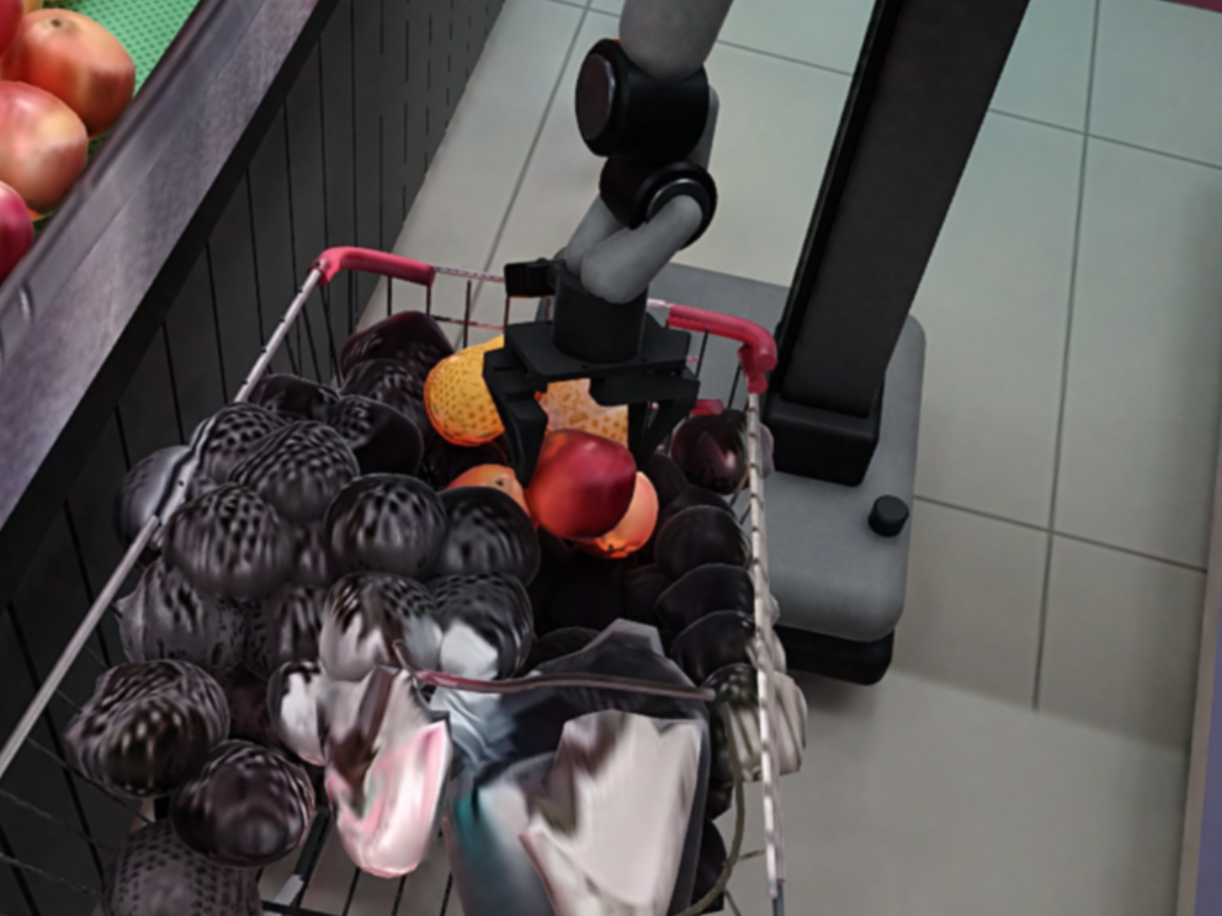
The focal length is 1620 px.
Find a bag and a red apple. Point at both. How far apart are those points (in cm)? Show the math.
Bag: at (530, 791), depth: about 98.3 cm
Red apple: at (561, 487), depth: about 104.6 cm
Gap across the image: about 19.1 cm
Depth gap = 104.6 - 98.3 = 6.3 cm
Distance = sqrt(gap across the image^2 + depth gap^2) = sqrt(19.1^2 + 6.3^2) = 20.1 cm
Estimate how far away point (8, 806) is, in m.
1.243
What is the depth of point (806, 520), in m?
1.781
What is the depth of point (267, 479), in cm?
103.7
